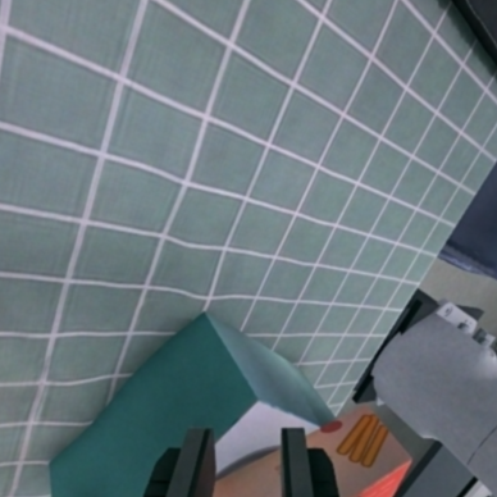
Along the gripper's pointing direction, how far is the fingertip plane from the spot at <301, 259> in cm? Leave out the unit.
21.1
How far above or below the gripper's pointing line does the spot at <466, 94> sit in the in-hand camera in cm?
12.1 up
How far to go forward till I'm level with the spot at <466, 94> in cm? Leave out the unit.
26.2
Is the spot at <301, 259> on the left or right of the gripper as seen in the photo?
right
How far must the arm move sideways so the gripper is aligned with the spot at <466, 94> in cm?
17.3 right
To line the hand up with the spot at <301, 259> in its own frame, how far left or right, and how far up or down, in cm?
3.1 right / 1.1 down
